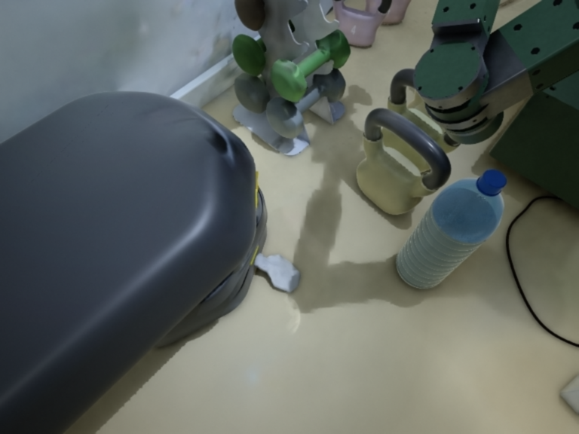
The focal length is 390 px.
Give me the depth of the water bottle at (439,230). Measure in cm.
around 57.7 centimeters

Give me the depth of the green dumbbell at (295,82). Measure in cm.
around 74.2 centimeters

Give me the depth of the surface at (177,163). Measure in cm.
around 57.3 centimeters

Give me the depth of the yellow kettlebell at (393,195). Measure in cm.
around 78.6 centimeters

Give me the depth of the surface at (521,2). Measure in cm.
around 122.6 centimeters

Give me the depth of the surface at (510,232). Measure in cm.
around 82.4 centimeters

